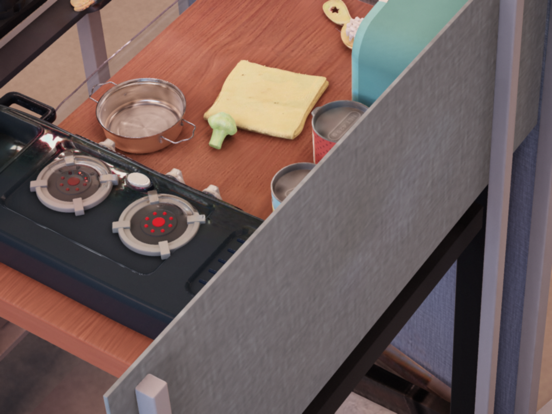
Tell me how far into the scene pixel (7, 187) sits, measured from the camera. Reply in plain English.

Pixel (7, 187) lies at roughly 1.64 meters from the camera.

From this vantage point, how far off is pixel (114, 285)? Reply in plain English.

The distance between the lens and pixel (114, 285) is 1.53 meters.

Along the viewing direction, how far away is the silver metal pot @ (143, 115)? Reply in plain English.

The silver metal pot @ (143, 115) lies at roughly 1.77 meters from the camera.

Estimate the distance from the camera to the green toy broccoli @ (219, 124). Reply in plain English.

From the viewpoint of this photo, the green toy broccoli @ (219, 124) is 1.72 meters away.

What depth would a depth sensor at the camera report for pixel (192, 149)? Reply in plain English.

The estimated depth of pixel (192, 149) from the camera is 1.73 meters.

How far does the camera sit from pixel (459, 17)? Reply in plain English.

Along the camera's viewing axis, pixel (459, 17) is 1.56 meters out.

